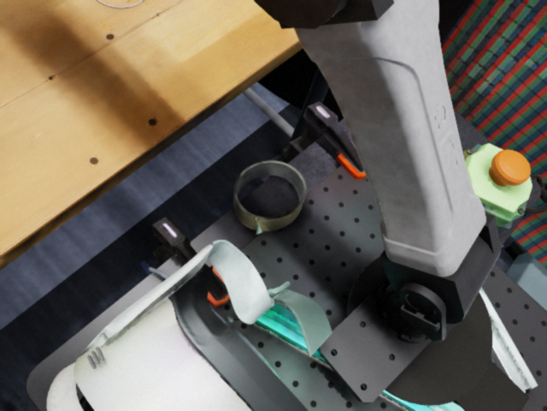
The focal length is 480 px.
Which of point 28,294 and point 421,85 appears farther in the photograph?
point 28,294

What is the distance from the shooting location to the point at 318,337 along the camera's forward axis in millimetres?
386

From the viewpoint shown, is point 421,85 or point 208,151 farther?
point 208,151

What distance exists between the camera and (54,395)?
0.331 m

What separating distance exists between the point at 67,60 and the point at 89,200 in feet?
0.584

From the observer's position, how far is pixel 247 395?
0.277 metres

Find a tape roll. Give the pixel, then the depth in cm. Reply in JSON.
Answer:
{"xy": [283, 219], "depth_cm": 51.4}

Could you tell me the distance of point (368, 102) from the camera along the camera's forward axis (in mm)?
269

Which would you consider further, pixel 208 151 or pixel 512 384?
pixel 208 151

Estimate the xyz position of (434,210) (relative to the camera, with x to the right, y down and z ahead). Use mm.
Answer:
(103, 3, 304)

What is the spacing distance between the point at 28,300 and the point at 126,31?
0.936 meters

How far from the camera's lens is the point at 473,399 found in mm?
470

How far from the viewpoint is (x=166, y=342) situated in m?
0.289

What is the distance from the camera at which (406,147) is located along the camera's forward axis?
27.7 cm

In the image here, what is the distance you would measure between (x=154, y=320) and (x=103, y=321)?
0.201 m

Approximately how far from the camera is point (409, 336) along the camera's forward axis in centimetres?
45.7

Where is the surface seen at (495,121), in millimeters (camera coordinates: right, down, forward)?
(559, -212, 1202)

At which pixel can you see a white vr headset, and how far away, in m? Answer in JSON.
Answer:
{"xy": [213, 375], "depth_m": 0.277}

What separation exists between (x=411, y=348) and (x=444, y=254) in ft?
0.568
